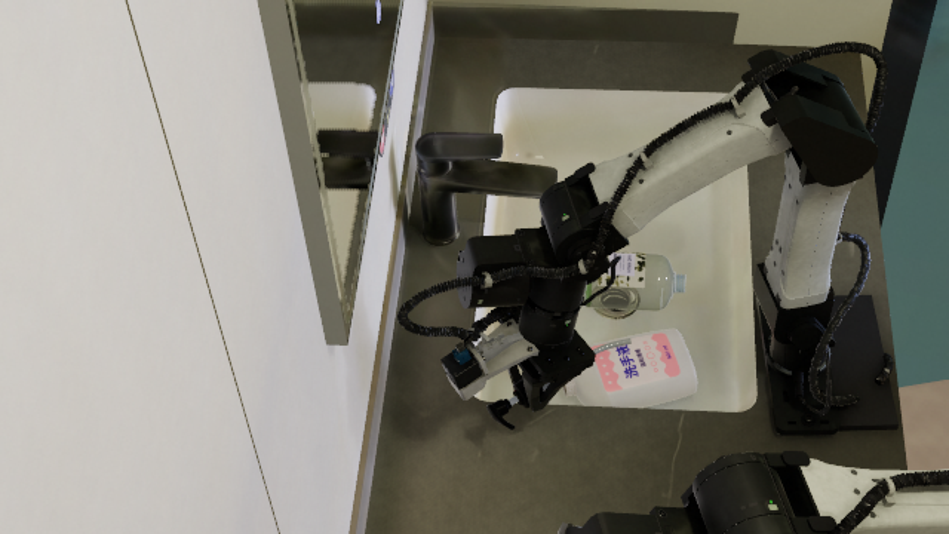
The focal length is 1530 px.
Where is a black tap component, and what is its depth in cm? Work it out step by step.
Location: (466, 150)
Edge pixels: (415, 147), (503, 147)
Apparent span = 503 - 415 = 88 px
Real span: about 10.2 cm
Distance from the camera = focal length * real span / apparent span = 1530 * 10.2 / 88 = 177.3 cm
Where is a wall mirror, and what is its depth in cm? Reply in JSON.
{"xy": [329, 114], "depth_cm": 126.7}
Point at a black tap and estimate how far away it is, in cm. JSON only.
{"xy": [441, 211], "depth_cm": 182.6}
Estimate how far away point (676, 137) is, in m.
1.412
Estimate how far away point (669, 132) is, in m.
1.400
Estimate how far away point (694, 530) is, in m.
1.041
